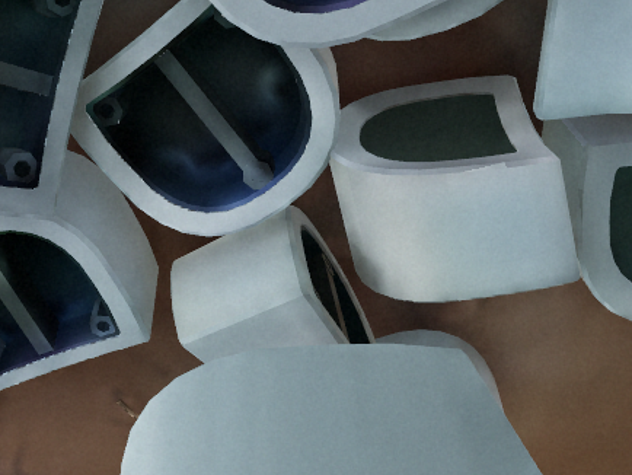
Query: distance from camera to point column 37, row 305? Round it.
Result: 17 cm.
Query: What's the camera depth reading for point column 265, row 9? Round it.
Result: 11 cm.
Query: At what distance from the camera does point column 56, row 346 appear? Round it.
Result: 17 cm.
